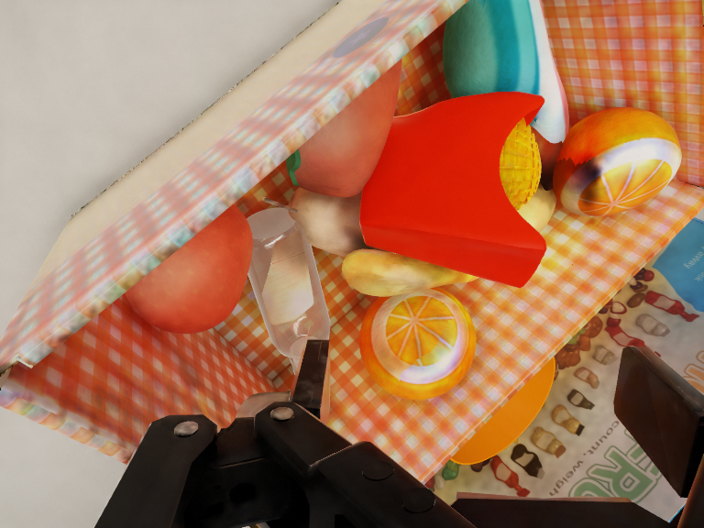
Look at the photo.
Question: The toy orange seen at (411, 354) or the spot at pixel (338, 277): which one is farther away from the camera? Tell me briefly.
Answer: the spot at pixel (338, 277)

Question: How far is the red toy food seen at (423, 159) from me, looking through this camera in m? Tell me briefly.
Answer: Around 0.223 metres.

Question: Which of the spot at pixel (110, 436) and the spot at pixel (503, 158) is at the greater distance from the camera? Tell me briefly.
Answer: Farther: the spot at pixel (503, 158)

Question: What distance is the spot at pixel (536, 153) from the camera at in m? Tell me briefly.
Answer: Around 0.227 metres.

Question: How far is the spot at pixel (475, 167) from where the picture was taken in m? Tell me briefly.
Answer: Approximately 0.219 metres.

